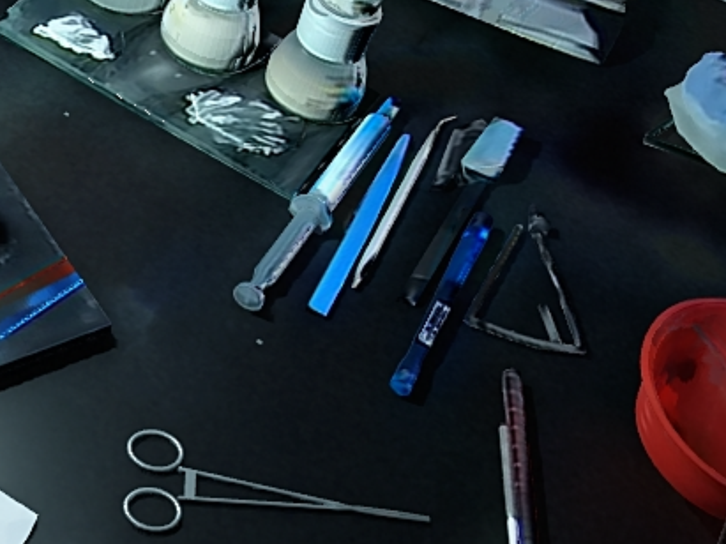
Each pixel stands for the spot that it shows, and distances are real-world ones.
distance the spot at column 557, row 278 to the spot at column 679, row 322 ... 8 cm.
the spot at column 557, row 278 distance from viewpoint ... 77 cm.
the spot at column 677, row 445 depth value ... 66 cm.
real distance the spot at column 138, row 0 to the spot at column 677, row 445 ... 35 cm.
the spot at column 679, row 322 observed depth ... 71 cm.
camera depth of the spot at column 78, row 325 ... 66 cm.
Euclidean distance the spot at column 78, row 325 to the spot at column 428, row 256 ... 19 cm.
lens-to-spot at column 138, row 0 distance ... 79 cm.
